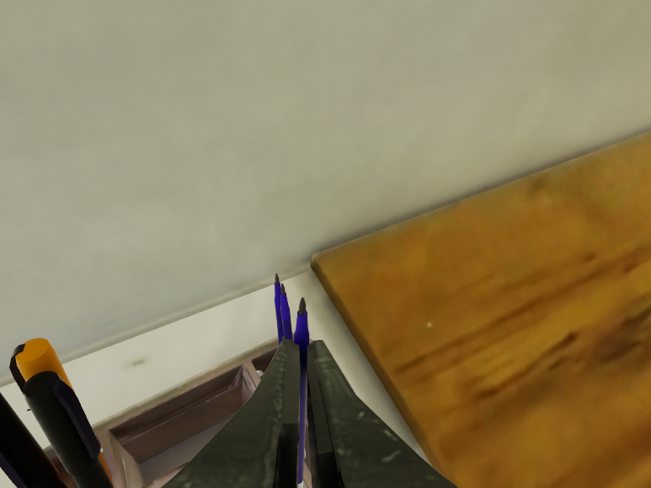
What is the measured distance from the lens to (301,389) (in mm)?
136

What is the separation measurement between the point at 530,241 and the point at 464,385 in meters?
0.148

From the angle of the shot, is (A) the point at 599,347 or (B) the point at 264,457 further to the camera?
(A) the point at 599,347

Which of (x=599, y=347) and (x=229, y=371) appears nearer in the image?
(x=229, y=371)

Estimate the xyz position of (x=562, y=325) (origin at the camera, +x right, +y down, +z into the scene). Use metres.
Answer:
(0.172, 0.059, 0.342)

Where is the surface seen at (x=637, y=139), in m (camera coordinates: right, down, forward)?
(0.325, -0.110, 0.496)

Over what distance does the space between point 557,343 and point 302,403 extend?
25.7 cm

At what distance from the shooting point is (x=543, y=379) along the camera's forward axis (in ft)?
1.031

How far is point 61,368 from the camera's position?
15.2cm

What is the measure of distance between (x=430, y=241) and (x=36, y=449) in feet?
0.950

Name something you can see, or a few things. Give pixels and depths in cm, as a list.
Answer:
- black cylinder [26, 473]: 16.3 cm

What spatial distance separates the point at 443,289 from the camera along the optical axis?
341 millimetres

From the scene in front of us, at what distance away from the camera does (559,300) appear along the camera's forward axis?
1.164 ft

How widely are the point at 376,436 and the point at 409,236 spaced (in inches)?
11.85

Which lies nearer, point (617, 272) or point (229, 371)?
point (229, 371)

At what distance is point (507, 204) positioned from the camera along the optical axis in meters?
0.405

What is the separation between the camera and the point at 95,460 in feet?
0.539

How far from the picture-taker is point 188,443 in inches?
10.27
